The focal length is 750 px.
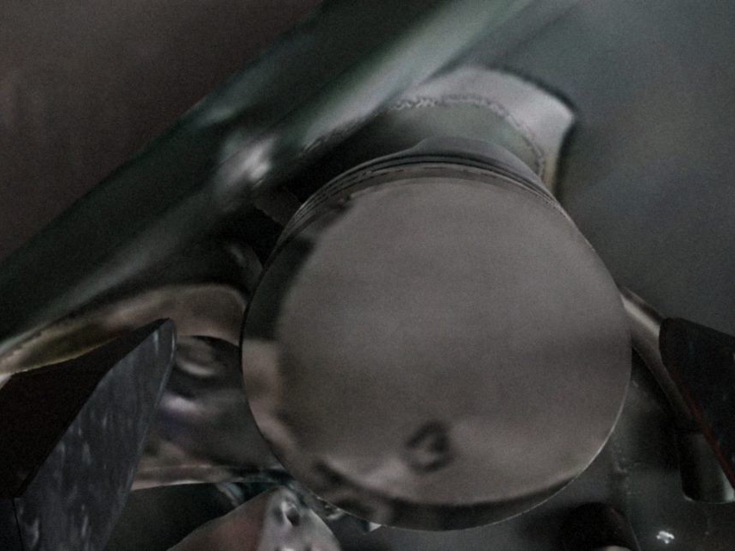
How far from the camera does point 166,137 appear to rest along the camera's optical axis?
0.129 meters

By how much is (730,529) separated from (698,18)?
0.448ft

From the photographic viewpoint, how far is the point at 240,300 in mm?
157

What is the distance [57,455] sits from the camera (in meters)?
0.080

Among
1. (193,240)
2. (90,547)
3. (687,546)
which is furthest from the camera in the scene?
(687,546)

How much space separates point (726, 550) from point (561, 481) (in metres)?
0.119

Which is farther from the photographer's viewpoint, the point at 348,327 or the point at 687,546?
the point at 687,546

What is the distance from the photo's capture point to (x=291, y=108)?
0.125 meters

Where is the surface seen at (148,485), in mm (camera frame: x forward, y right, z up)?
(170, -50, -48)

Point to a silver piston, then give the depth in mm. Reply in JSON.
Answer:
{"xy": [451, 332], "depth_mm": 118}

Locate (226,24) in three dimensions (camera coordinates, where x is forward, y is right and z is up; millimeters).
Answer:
(177, -34, 60)

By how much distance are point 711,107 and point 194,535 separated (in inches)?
5.85

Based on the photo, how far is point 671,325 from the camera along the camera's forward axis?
12.5 centimetres

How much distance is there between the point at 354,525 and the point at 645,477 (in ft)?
0.269

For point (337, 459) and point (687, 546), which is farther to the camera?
point (687, 546)

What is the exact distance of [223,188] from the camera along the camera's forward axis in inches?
5.53

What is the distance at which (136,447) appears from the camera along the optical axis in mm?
107

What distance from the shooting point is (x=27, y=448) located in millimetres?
79
